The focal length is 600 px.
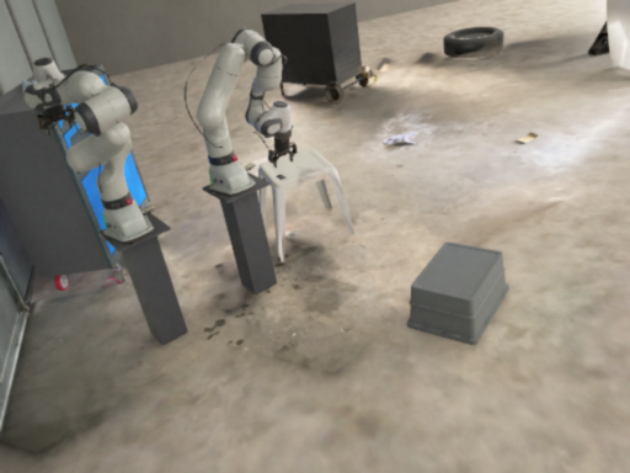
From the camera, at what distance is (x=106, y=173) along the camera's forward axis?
7.737 ft

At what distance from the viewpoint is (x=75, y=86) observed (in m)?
2.02

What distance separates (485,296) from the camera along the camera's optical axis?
7.967ft

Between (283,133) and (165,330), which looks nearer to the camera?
(165,330)

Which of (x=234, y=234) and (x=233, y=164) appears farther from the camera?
(x=234, y=234)

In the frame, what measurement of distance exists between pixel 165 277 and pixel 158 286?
0.05m

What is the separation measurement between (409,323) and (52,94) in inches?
64.62

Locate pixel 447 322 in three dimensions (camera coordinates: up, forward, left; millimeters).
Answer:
(-347, 2416, -536)

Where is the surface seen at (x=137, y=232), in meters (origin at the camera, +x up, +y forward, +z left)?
(0.017, 2.391, 0.713)

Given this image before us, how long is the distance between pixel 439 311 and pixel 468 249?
36.7cm

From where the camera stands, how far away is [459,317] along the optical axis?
236.5 centimetres

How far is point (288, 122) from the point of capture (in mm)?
2804

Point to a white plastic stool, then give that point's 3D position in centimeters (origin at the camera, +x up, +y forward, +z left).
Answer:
(307,173), at (32.7, 307.3, 4.1)

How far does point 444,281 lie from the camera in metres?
2.44

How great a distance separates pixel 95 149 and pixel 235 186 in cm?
63.5

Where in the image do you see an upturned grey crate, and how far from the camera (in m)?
(463, 299), 2.324 m

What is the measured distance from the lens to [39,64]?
88.77 inches

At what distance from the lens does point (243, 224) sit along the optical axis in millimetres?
2731
